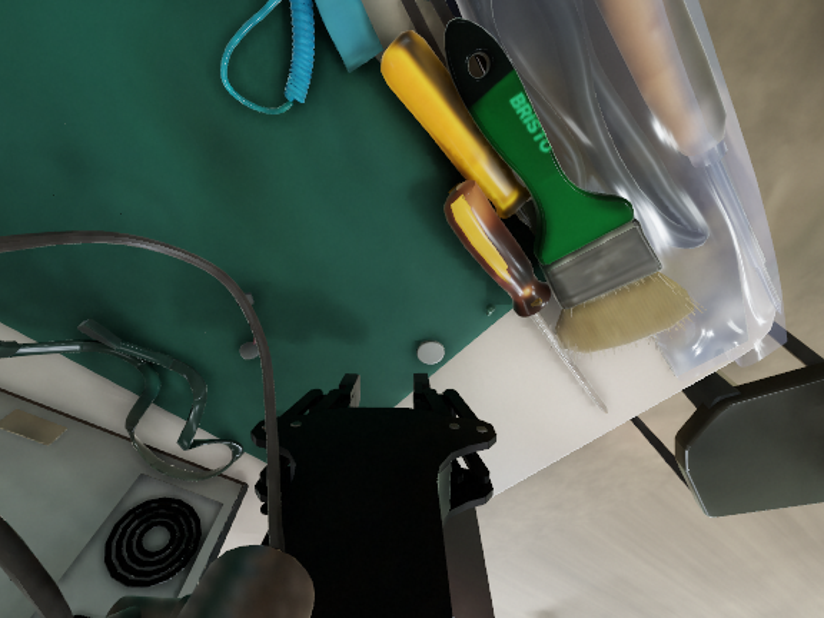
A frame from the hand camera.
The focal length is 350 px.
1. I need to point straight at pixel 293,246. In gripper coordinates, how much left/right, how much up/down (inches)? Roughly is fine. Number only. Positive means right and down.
[-2, -3]
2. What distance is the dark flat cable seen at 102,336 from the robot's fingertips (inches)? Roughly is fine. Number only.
8
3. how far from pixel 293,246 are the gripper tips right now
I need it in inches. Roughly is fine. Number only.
4
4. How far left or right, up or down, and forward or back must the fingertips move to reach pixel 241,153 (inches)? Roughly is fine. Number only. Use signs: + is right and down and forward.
[-3, -5, 1]
